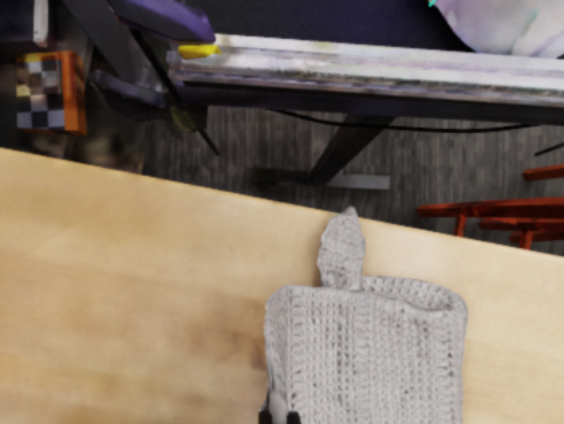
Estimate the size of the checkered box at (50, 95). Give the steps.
Actual span ≈ 20.4 cm
Opposite edges: (48, 52), (52, 134)
Span in pixels = √((52 - 48)² + (134 - 52)²) = 82 px
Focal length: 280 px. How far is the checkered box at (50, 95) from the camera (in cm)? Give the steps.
Depth = focal length × actual span / span in pixels = 280 × 20.4 / 82 = 69.7 cm
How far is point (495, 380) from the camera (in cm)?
21.7
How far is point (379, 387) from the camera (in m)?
0.210
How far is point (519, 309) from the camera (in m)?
0.218
